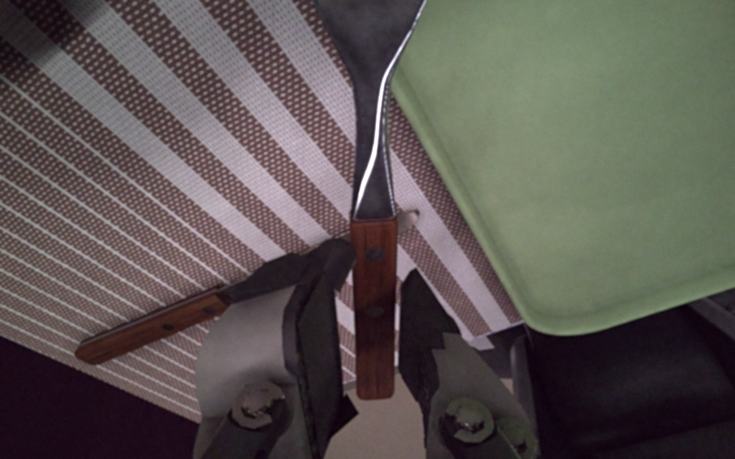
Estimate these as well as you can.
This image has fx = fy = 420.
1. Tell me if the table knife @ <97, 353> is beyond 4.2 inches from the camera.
Yes.
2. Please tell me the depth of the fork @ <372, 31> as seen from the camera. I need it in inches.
That's 3.1 inches.
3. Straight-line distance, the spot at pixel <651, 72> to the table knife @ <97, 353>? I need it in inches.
It's about 10.9 inches.
